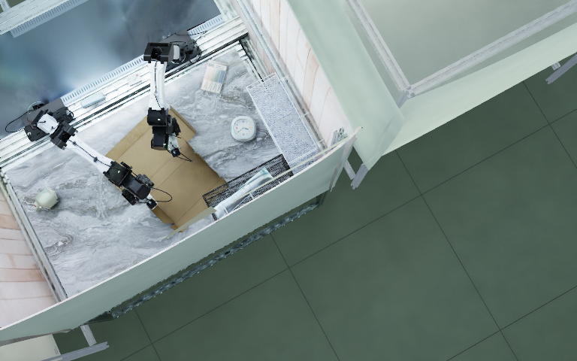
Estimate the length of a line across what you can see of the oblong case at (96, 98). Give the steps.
Physical size: about 10.7 cm
Edge pixels: (81, 105), (105, 95)
Size in the image = sqrt((105 - 81)^2 + (105 - 95)^2) = 26 px
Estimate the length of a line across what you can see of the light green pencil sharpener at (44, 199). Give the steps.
Physical size: about 9.4 cm
Edge pixels: (36, 207), (54, 192)
Size in the image = sqrt((54 - 36)^2 + (207 - 192)^2) = 23 px
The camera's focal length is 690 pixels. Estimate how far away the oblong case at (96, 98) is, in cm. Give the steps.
Depth = focal length * physical size / size in the image = 690 * 10.7 / 26 = 284.0 cm
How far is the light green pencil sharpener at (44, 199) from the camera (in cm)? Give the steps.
Depth = focal length * physical size / size in the image = 690 * 9.4 / 23 = 282.0 cm
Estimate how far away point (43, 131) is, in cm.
287.6
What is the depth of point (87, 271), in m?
2.80
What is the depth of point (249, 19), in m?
2.51
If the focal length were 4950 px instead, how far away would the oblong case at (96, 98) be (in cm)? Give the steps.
Depth = focal length * physical size / size in the image = 4950 * 10.7 / 26 = 2037.1 cm
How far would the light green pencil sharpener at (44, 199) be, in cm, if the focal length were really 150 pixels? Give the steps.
Depth = focal length * physical size / size in the image = 150 * 9.4 / 23 = 61.3 cm
